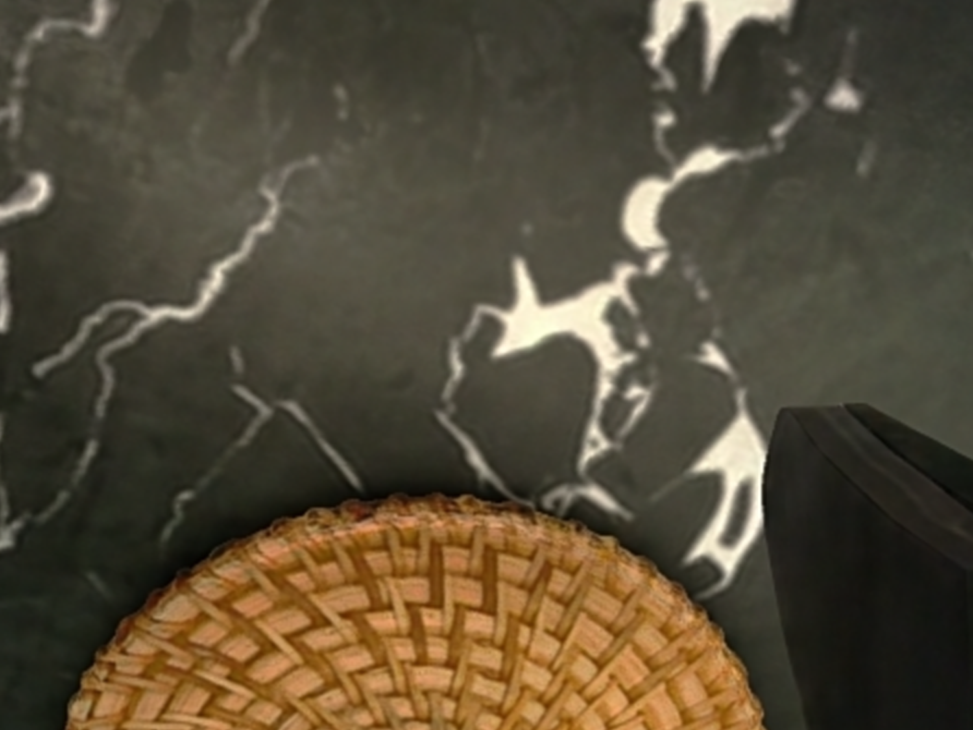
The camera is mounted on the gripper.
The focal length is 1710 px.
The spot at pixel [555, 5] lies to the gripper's right.
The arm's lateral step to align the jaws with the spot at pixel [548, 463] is 39 millimetres to the right.
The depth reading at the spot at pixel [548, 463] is 242 millimetres.
